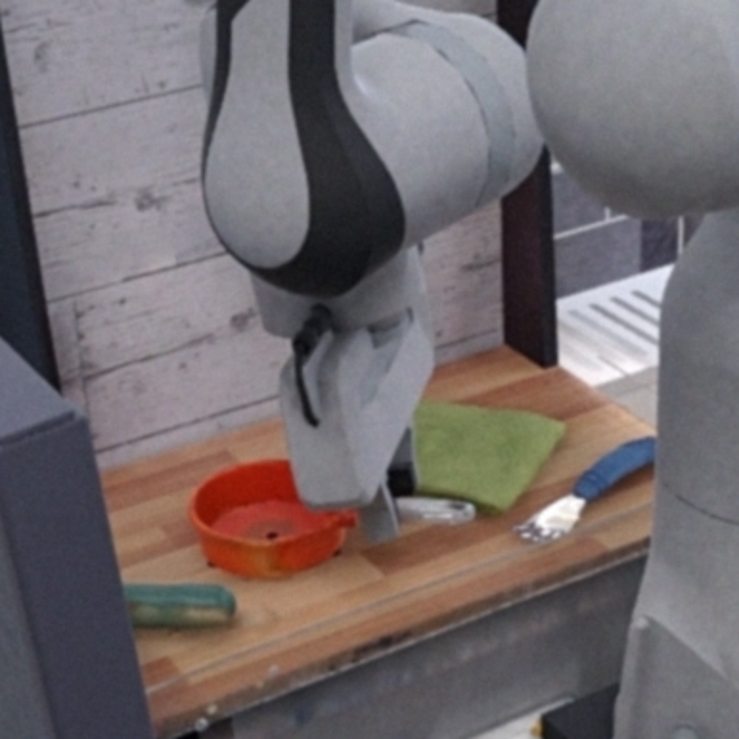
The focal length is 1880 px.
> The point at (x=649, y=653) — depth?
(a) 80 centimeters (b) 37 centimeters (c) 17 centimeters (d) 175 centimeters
(a)
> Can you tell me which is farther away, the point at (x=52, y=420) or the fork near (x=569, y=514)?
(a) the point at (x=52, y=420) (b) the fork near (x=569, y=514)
(b)
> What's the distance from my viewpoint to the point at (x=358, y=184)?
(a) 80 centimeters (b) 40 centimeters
(a)
